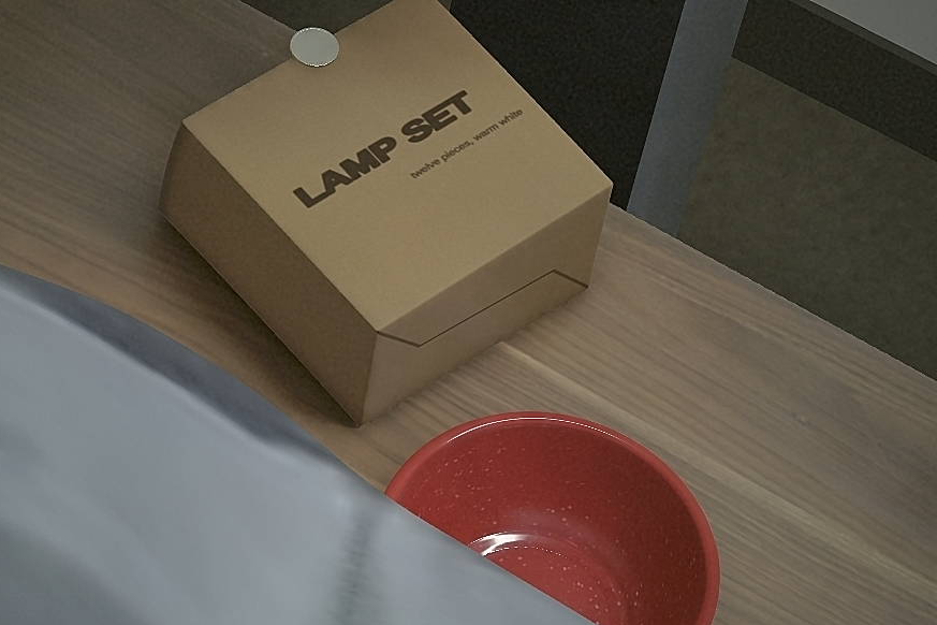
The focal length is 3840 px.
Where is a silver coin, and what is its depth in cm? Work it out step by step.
Pixel: (320, 46)
Endpoints: (290, 47), (339, 47)
Span in the image = 339 - 290 = 49 px
True span: about 2.4 cm
Distance = focal length * true span / span in the image = 3840 * 2.4 / 49 = 188.1 cm
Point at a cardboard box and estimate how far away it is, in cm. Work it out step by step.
Pixel: (346, 173)
Endpoints: (269, 70), (513, 333)
Span in the image = sqrt((513 - 269)^2 + (333 - 70)^2) = 359 px
True span: about 17.7 cm
Distance = focal length * true span / span in the image = 3840 * 17.7 / 359 = 189.3 cm
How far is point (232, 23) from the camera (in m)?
2.01
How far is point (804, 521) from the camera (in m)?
1.87
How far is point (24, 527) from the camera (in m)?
0.93
